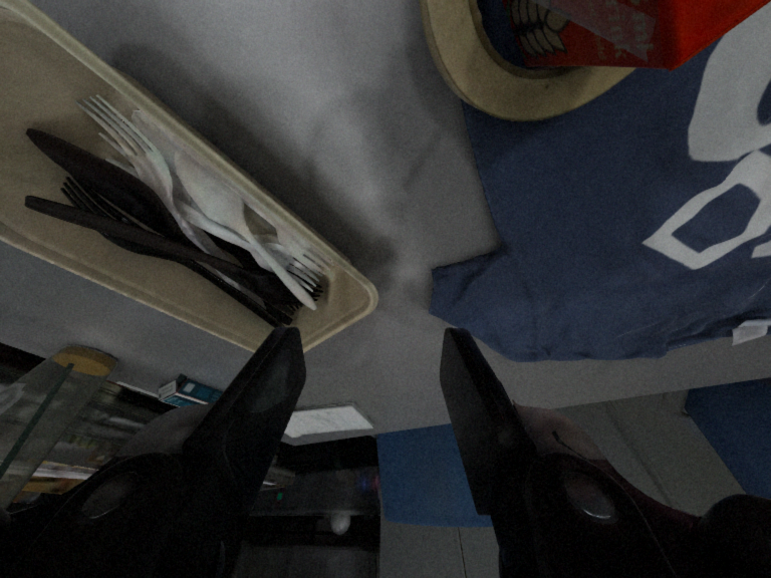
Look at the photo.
I'd like to know the vertical offset, gripper frame, from my fingers' line to the dark plastic utensil at 67,155. (in mm) Answer in a sentence.
In the gripper frame, the vertical correction needed to align with the dark plastic utensil at 67,155 is 67 millimetres up.
I'd like to know the vertical offset, gripper frame, from my fingers' line to the white plastic spoon at 229,214. (in mm) Answer in a sentence.
In the gripper frame, the vertical correction needed to align with the white plastic spoon at 229,214 is 33 millimetres up.
I'd like to know the vertical offset, gripper frame, from my fingers' line to the white plastic fork at 151,168. (in mm) Answer in a sentence.
In the gripper frame, the vertical correction needed to align with the white plastic fork at 151,168 is 62 millimetres up.
I'd like to know the vertical offset, gripper frame, from my fingers' line to pixel 76,130. (in mm) Answer in a sentence.
In the gripper frame, the vertical correction needed to align with pixel 76,130 is 81 millimetres up.
